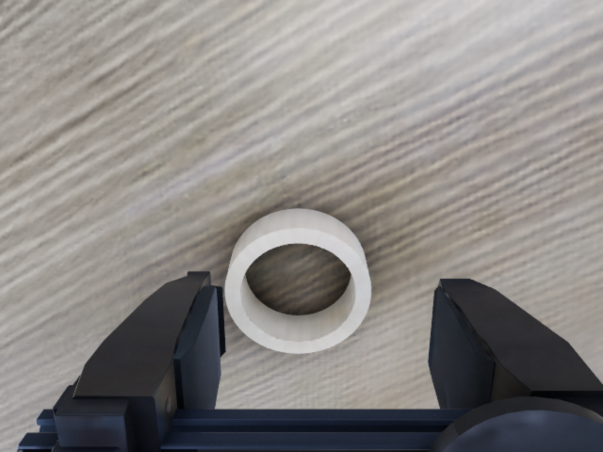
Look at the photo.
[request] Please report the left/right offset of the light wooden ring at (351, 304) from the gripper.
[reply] Right 0.9 cm.
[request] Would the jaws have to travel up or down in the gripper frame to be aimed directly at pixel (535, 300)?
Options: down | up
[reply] down
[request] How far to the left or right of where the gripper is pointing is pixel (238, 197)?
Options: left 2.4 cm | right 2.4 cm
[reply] left 2.4 cm
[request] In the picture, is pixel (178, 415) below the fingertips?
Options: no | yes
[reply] yes
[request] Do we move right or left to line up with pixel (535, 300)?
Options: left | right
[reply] right
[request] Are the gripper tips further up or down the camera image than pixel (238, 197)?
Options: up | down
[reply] down
